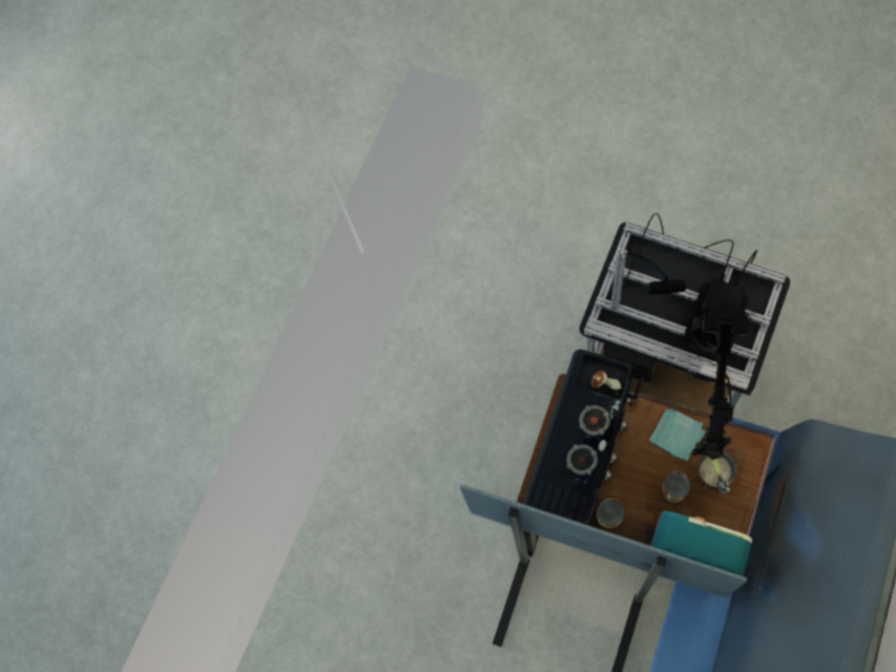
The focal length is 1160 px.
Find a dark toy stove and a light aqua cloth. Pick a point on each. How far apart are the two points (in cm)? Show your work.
Dark toy stove: at (581, 419), depth ≈ 303.7 cm
Light aqua cloth: at (671, 428), depth ≈ 306.3 cm
Offset across the image ≈ 24.1 cm
Depth offset = 306.3 - 303.7 = 2.6 cm
Total distance = sqrt(offset across the image^2 + depth offset^2) = sqrt(24.1^2 + 2.6^2) = 24.2 cm
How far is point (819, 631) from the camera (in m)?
2.786
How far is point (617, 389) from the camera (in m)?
3.082
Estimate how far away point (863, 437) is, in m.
2.934
